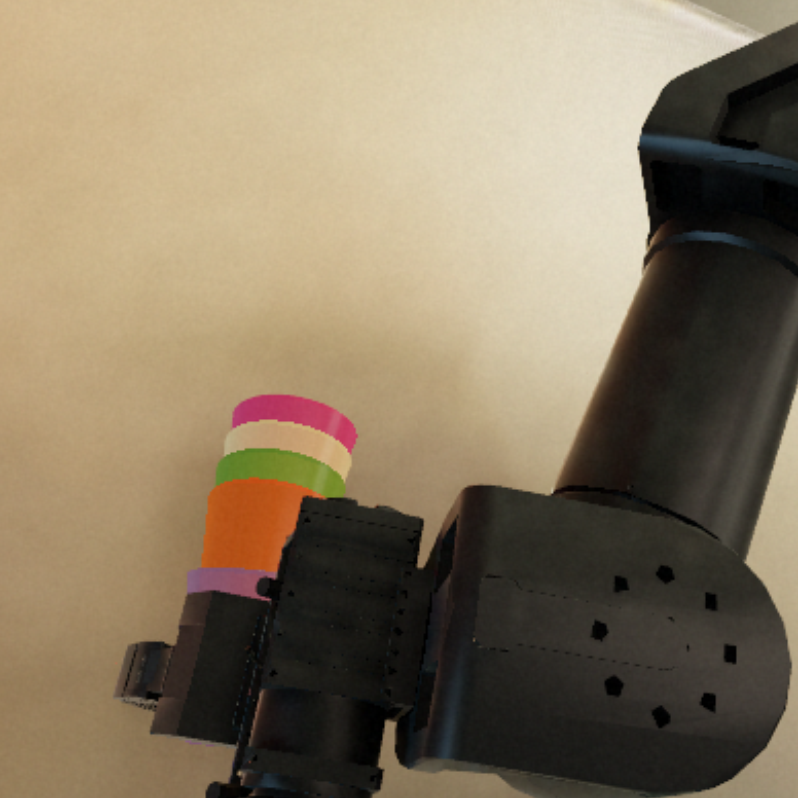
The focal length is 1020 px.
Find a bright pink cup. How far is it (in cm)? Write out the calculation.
Position in the image: (313, 416)
Opposite edges: (237, 405), (355, 432)
Apparent size = sqrt((355 - 237)**2 + (432 - 405)**2) = 121 px
True size ~ 7.3 cm
Distance = focal length * true size / apparent size = 1020 * 7.3 / 121 = 61.5 cm
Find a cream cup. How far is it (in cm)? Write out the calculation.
Position in the image: (241, 441)
Opposite edges: (228, 432), (351, 459)
Apparent size = sqrt((351 - 228)**2 + (459 - 432)**2) = 126 px
True size ~ 7.4 cm
Distance = focal length * true size / apparent size = 1020 * 7.4 / 126 = 59.9 cm
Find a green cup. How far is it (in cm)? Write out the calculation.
Position in the image: (319, 482)
Opposite edges: (218, 465), (341, 476)
Apparent size = sqrt((341 - 218)**2 + (476 - 465)**2) = 123 px
True size ~ 7.1 cm
Distance = focal length * true size / apparent size = 1020 * 7.1 / 123 = 58.9 cm
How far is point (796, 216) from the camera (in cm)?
41.4
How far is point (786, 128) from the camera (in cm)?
39.5
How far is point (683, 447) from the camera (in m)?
0.361
